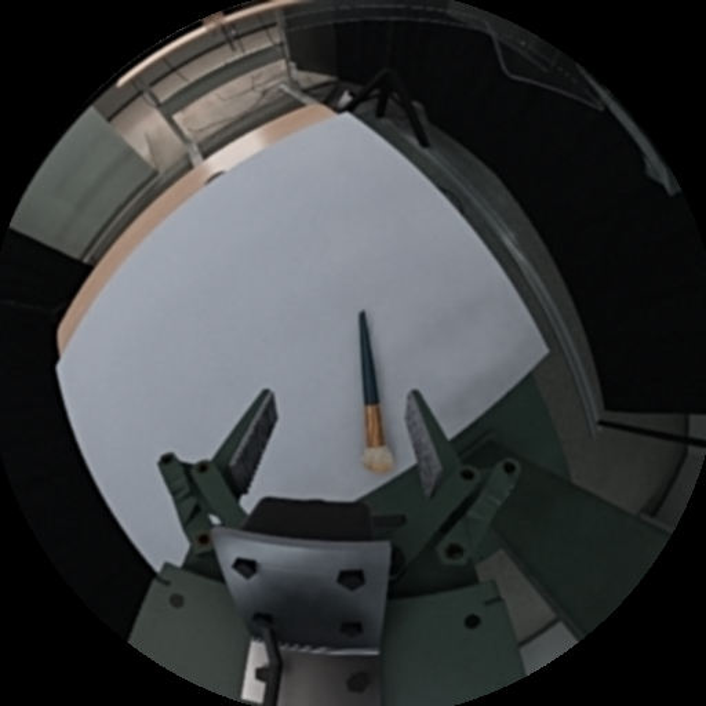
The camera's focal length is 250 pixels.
How far off is point (244, 388) from point (382, 261)?
a: 14.0 cm
b: 33.8 cm
c: 21.8 cm
Answer: c
Where along the depth axis is point (348, 124), counting from the camera?
a: 29.3 cm
b: 20.5 cm
Answer: a
Need depth of point (244, 388) from the camera.
a: 55.2 cm
b: 27.4 cm
Answer: b
camera to point (208, 269) distance pls
a: 18.3 cm
b: 28.3 cm
Answer: b
how far away is point (382, 261) from the camera in this shot
a: 18.6 cm
b: 27.9 cm
c: 12.4 cm
Answer: b
Tell me how far it is between point (208, 269) and point (105, 356).
a: 25.5 cm
b: 15.6 cm
Answer: a
Depth estimate for point (357, 309), please.
a: 12.8 cm
b: 27.7 cm
Answer: b
